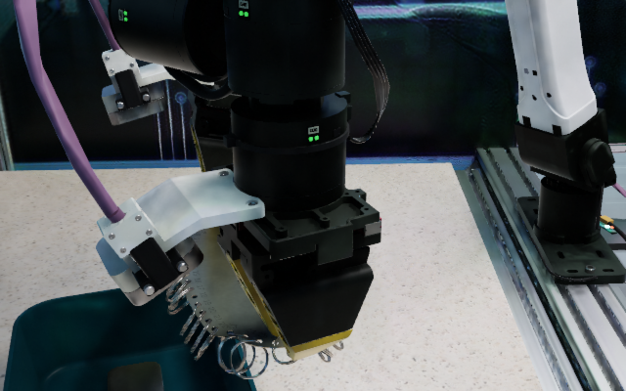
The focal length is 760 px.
Roughly how far is the spot at pixel 562,76 from the spot at pixel 206,149 in the actual scene in mm? Leave out the unit. -> 376
Say the depth of the spot at pixel 360,305. Report lengths in mm. Leave out the unit. -> 395
Less than 2000 millimeters from the camera: is that where the spot at pixel 477,85 is? Return a boolean. -> True
How far does the spot at pixel 623,381 lie from the point of view of this shot in mm? Leave out the unit. -> 613
please estimate depth for the spot at pixel 413,319
Report lengths in mm. Leave out the unit. -> 705
